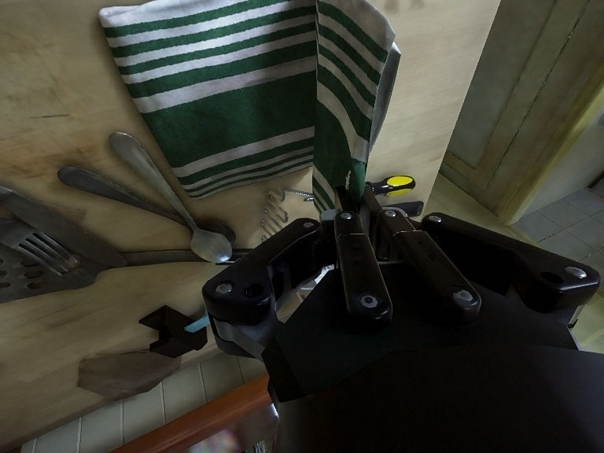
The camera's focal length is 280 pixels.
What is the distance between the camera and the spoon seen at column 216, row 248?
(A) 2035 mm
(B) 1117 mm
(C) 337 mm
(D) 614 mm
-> C
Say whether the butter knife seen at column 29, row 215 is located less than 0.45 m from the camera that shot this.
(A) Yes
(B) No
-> A
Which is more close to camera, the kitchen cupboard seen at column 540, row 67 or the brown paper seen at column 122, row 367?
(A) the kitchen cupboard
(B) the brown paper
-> B
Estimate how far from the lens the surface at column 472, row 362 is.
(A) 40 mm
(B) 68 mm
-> A
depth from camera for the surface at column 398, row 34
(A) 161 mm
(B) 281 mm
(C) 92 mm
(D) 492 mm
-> B
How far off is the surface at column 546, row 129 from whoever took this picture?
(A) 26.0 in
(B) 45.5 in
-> A
